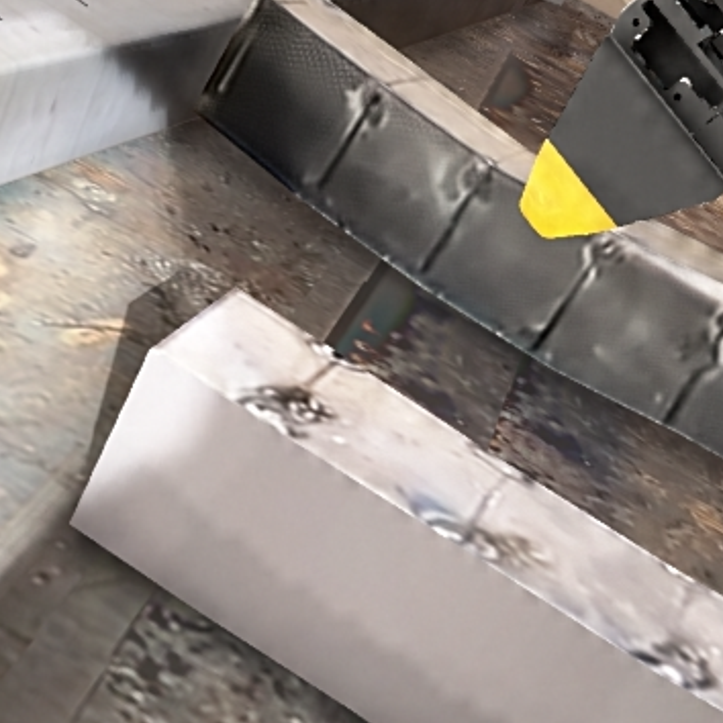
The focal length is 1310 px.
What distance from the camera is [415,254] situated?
0.501 meters

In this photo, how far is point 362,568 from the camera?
0.940ft

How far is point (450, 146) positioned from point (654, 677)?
0.848 feet

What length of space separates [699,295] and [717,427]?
0.049m

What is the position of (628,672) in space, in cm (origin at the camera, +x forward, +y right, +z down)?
(27.3, 5.5, 6.4)

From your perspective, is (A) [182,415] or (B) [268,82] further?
(B) [268,82]

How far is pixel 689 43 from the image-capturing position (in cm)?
40.3

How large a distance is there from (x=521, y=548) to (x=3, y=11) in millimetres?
245

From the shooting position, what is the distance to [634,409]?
48.9 cm

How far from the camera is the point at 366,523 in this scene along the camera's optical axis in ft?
0.925

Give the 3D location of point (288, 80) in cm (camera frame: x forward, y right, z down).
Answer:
(49.9, -2.8, -10.7)

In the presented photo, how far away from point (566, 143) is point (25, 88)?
16.9cm

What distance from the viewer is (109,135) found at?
1.531ft

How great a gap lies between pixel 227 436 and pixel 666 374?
0.241 meters

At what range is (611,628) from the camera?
10.91 inches

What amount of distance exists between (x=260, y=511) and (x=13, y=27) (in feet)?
0.649

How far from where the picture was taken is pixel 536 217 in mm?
451

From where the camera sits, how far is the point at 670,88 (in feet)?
1.343

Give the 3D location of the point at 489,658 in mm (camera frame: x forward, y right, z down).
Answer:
(284, 27, 64)
